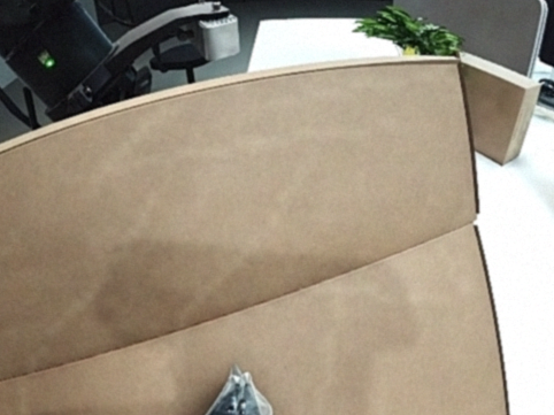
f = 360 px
Nearest to the fingers out of pixel (281, 118) and pixel (252, 261)?
pixel (252, 261)
For alignment with pixel (207, 114), what lateral step should the arm take? Answer in metres.
left: 0.008 m
What is the remaining forward travel for the fingers to reach pixel (207, 114)? Answer in metres.
~0.021 m
